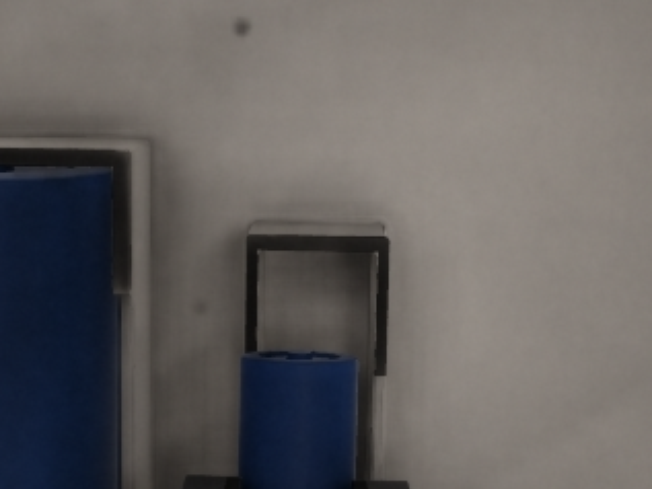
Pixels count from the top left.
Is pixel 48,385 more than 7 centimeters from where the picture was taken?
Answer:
yes
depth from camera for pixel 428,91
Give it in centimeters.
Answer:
17.0 centimeters, roughly.
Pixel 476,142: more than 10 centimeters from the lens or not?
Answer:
yes
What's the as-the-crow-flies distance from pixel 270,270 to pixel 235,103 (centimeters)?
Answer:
It comes to 2.3 centimeters.
